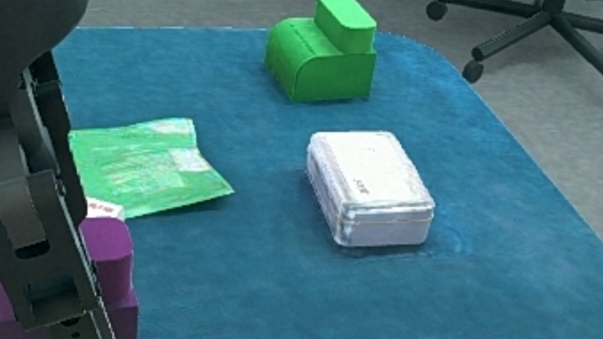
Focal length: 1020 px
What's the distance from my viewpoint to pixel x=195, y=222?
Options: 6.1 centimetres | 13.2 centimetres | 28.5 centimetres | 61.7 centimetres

61.7 centimetres

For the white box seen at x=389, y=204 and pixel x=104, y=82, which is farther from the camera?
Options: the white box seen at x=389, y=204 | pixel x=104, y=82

pixel x=104, y=82

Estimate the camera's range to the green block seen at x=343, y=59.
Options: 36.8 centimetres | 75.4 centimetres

75.4 centimetres

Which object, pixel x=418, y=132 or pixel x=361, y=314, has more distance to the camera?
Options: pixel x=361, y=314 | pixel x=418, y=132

pixel x=418, y=132

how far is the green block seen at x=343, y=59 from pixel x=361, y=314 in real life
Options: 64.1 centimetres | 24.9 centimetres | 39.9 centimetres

24.9 centimetres

